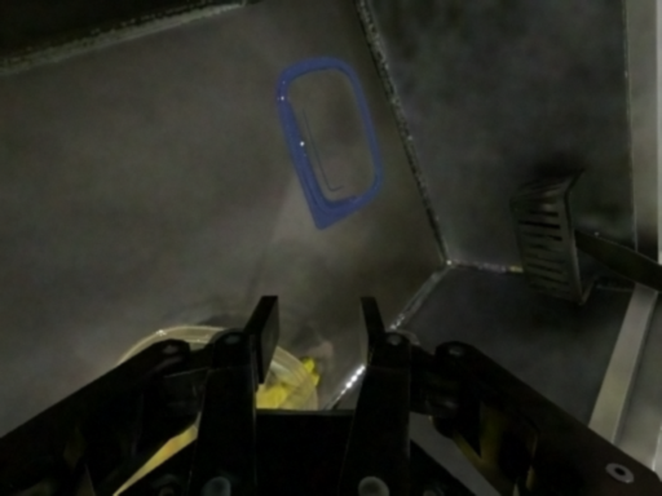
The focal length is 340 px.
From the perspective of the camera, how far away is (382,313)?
0.43 m

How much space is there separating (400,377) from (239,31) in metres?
0.31

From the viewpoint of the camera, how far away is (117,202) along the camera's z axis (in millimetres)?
242

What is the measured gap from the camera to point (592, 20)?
0.27m

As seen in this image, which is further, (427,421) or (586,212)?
(586,212)

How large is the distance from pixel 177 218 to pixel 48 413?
0.21 m

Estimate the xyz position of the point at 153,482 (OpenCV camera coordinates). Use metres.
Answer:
(-0.035, 0.046, 0.066)

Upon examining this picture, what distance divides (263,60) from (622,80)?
30.2 cm

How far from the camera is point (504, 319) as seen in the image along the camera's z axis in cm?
39.3

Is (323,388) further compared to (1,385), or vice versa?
(323,388)

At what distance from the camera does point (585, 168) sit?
32.8 centimetres

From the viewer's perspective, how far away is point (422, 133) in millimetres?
416

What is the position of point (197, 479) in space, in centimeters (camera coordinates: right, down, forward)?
(-2.4, 4.1, 5.9)

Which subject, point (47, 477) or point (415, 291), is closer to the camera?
point (47, 477)

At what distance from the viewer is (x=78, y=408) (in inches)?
3.19

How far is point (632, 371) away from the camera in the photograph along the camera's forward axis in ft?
0.95

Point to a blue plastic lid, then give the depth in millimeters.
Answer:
[314,194], 344 millimeters

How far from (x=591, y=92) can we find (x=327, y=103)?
238 millimetres
